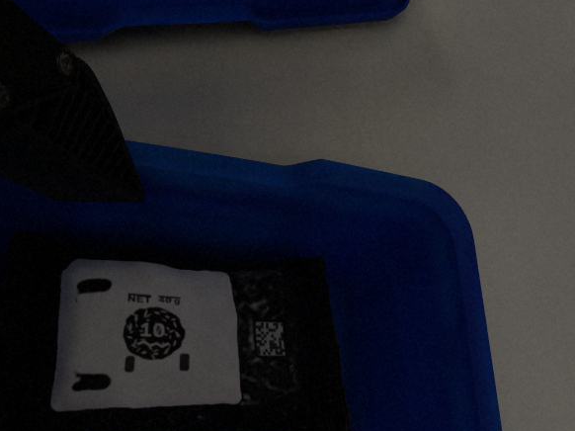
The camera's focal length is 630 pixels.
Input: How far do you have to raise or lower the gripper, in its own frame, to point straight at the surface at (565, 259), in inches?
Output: up 2.3
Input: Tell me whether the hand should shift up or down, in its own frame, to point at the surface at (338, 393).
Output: down
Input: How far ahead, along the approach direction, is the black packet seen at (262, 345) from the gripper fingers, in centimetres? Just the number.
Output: 7.5
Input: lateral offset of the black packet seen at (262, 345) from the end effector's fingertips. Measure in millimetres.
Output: right 27
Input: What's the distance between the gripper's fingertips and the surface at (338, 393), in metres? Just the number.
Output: 0.119
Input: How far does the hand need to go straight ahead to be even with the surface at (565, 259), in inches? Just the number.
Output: 9.2
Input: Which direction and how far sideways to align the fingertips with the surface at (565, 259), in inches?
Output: right 7.4
